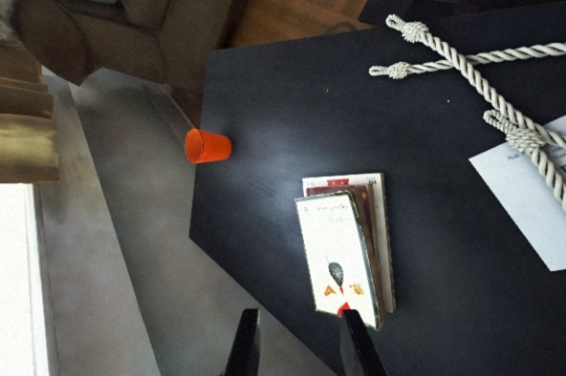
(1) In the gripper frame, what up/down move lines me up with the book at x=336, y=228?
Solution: 0.033m down
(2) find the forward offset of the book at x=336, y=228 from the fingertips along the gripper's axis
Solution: 0.213m
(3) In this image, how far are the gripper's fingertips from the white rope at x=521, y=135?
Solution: 0.272m
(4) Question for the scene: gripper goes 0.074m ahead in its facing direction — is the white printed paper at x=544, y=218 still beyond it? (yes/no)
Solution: yes
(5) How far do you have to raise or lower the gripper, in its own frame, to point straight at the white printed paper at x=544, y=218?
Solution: 0.011m up
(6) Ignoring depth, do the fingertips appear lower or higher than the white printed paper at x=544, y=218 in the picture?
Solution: lower
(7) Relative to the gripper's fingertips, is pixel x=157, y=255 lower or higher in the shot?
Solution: higher
